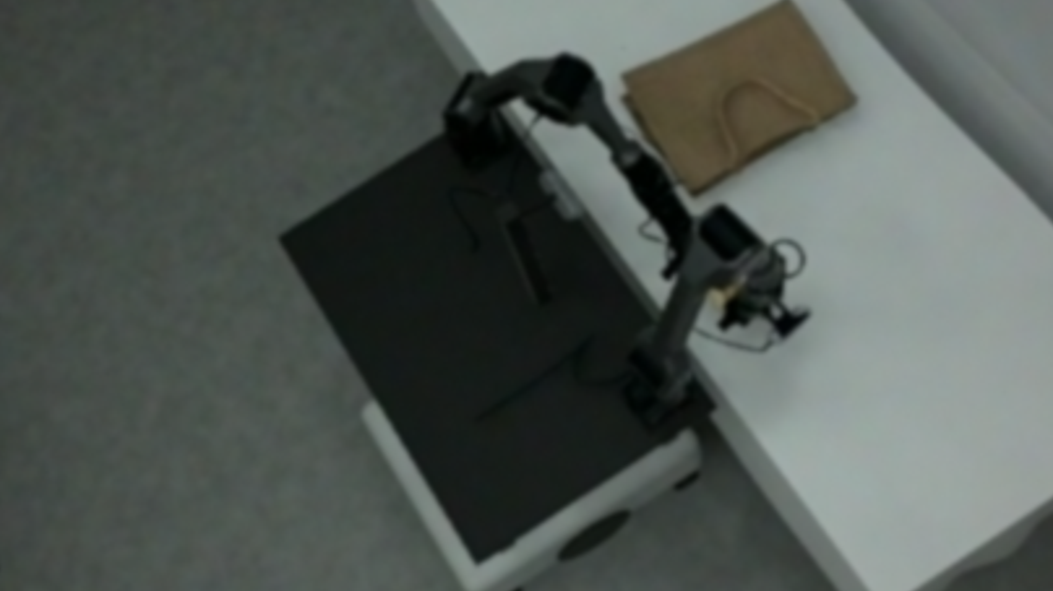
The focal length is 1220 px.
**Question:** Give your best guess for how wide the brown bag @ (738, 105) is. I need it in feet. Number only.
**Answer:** 1.2

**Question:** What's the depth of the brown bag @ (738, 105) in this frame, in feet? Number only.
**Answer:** 7.5

